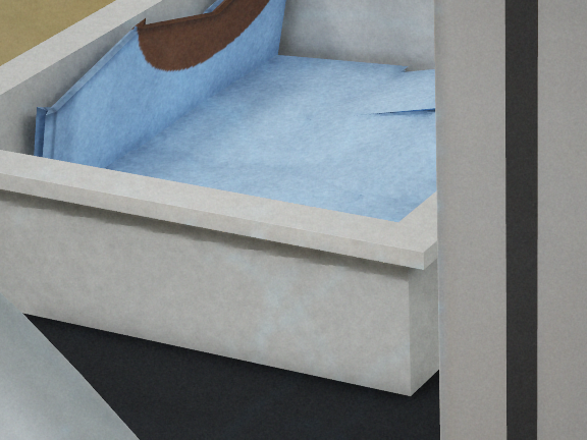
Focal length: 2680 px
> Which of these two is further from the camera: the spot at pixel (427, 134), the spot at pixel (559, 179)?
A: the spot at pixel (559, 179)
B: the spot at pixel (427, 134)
B
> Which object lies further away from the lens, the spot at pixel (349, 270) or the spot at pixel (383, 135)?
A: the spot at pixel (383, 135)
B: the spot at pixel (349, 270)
A
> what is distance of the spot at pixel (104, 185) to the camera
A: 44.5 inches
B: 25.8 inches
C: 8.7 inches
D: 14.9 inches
A
